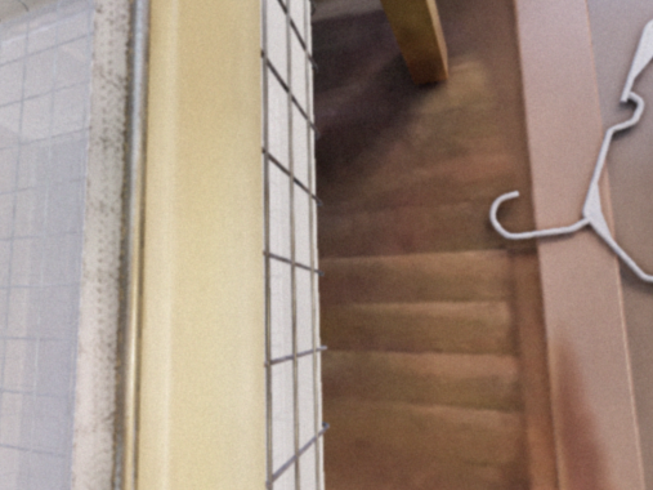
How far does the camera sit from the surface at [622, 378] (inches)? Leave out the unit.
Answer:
25.9
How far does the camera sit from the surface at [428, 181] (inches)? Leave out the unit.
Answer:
29.7
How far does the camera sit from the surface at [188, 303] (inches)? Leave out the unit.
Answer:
3.1
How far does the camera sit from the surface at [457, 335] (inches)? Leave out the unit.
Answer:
28.4
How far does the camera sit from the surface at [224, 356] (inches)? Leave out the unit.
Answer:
3.5
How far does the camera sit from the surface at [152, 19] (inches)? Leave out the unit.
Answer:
3.2
